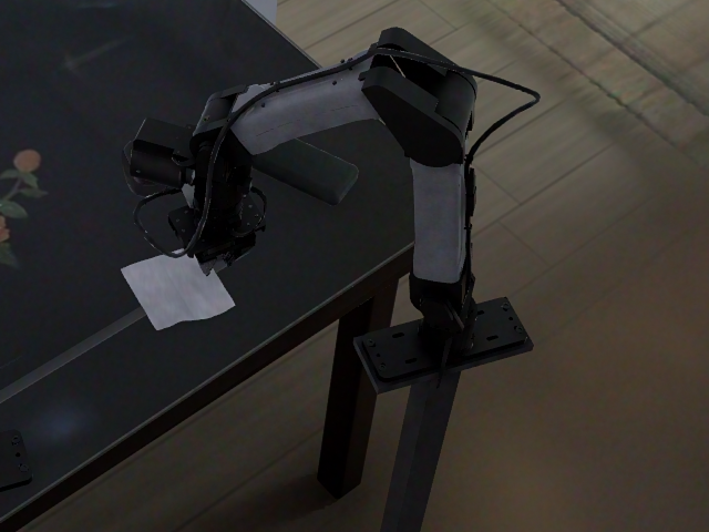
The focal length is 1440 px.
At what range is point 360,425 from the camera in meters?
2.34

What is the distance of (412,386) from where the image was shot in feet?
6.11

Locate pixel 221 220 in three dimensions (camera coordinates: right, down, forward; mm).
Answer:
(-155, -53, 1665)

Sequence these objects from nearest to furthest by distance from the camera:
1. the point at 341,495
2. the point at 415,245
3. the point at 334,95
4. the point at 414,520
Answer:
the point at 334,95 → the point at 415,245 → the point at 414,520 → the point at 341,495

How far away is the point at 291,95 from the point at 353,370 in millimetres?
781

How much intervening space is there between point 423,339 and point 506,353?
107 millimetres

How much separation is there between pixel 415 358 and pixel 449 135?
385mm

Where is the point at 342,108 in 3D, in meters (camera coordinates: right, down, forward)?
(-0.012, -0.163, 1.479)

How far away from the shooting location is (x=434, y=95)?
146.3 centimetres

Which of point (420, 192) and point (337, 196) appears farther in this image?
point (337, 196)

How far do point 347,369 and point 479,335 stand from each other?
1.575 feet

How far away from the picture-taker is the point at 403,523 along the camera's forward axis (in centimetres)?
207.9

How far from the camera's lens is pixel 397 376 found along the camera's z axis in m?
1.72

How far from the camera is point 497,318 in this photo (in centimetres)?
179.1

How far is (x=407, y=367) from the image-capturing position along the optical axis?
1731 millimetres

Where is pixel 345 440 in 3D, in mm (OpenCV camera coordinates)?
(-15, 285, 2349)

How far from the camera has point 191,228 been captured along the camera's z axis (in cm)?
169.6

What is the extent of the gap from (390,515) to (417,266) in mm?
591

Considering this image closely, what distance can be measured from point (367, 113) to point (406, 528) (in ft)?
2.71

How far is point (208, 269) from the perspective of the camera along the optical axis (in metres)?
1.75

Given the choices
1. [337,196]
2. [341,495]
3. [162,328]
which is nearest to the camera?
[162,328]

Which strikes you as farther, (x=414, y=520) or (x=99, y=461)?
(x=414, y=520)

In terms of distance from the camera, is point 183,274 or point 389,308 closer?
point 183,274
